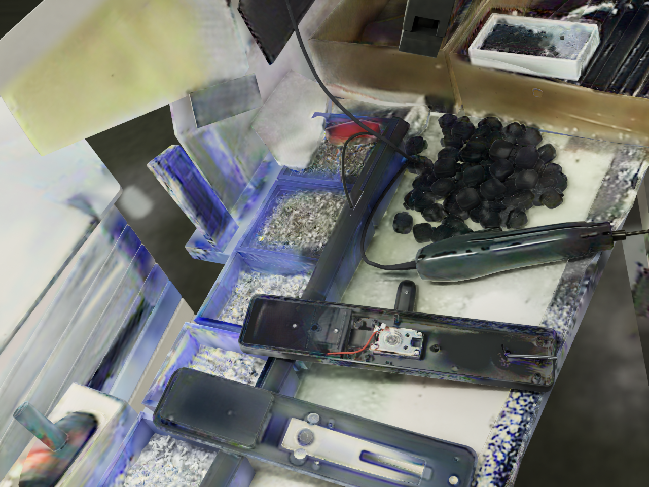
The point at x=243, y=246 sits 120.9 cm from the camera.
Given the black housing @ x=300, y=326 and the point at x=607, y=21, the farther one from the lens is the point at x=607, y=21.
Between the dark back plate @ x=361, y=464 and the cap @ x=498, y=151, the nearer to the camera turns out to be the dark back plate.
The dark green electric screwdriver @ x=461, y=251 is at a depth of 110.7 cm.
From the cap @ x=498, y=151 to the white box @ x=541, y=37 it is 16.2 cm.
The distance from the dark green electric screwdriver @ x=461, y=251 to the dark back plate @ x=361, y=464 is 28.3 cm.
The white box @ x=541, y=37 sits 124.3 cm from the camera.
The distance from the camera to the point at x=337, y=40 is 147.8 cm.
